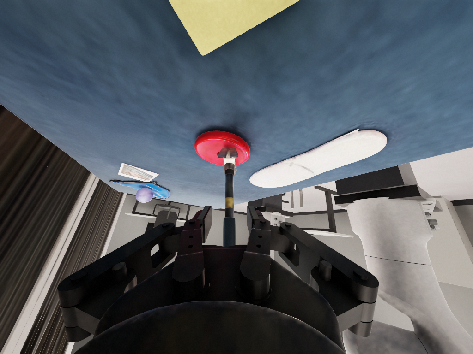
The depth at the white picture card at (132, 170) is 41 centimeters.
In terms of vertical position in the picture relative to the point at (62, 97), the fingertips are further down.
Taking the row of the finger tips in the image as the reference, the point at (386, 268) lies below it.
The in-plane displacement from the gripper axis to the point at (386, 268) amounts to 35 centimeters to the right and 19 centimeters down.
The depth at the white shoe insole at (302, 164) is 26 centimeters.
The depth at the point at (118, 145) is 29 centimeters.
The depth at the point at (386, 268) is 32 centimeters.
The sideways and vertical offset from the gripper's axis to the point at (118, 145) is 23 centimeters to the left and 9 centimeters up.
